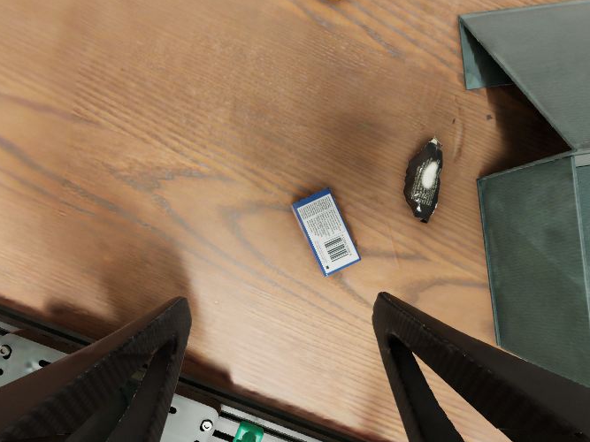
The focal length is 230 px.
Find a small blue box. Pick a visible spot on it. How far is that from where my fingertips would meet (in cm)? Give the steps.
Where the fingertips would meet: pixel (280, 306), depth ≈ 9.4 cm
Small blue box: pixel (326, 227), depth ≈ 21.8 cm
Ahead = object depth - fingertip depth = 21.8 - 9.4 = 12.4 cm
Right of the fingertips ≈ 4.4 cm
Down from the fingertips ≈ -3.6 cm
Distance = √(ahead² + right² + down²) = √(12.4² + 4.4² + (-3.6)²) = 13.6 cm
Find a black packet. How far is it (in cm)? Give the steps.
Position in the image: (419, 188)
Opposite edges: (417, 218), (427, 143)
Span in pixels = √((427 - 417)² + (218 - 143)²) = 76 px
Actual span ≈ 7.2 cm
Depth = focal length × actual span / span in pixels = 230 × 7.2 / 76 = 21.8 cm
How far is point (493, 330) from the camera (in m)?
0.249
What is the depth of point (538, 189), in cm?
19.2
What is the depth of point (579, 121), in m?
0.173
